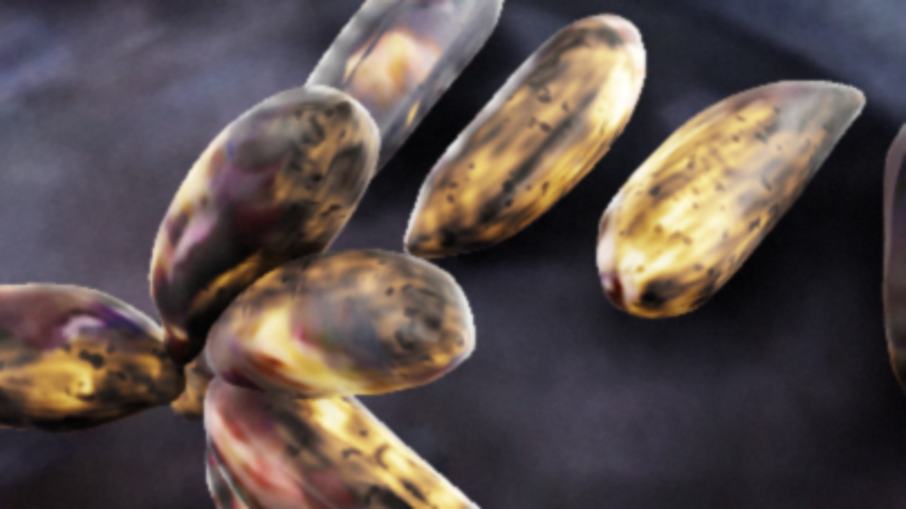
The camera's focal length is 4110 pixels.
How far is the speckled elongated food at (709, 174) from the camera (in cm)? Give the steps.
Actual size: about 3.0 cm
Opposite edges: (667, 139), (771, 228)
Size in the image = sqrt((771 - 667)^2 + (228 - 139)^2) = 137 px
Distance from the camera = focal length * actual size / size in the image = 4110 * 3.0 / 137 = 90.0 cm
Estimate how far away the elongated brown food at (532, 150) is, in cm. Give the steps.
Actual size: about 2.6 cm
Opposite edges: (484, 108), (572, 185)
Size in the image = sqrt((572 - 484)^2 + (185 - 108)^2) = 117 px
Distance from the camera = focal length * actual size / size in the image = 4110 * 2.6 / 117 = 91.3 cm
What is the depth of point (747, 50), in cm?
95.1
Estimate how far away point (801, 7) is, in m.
0.96
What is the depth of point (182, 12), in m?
0.98
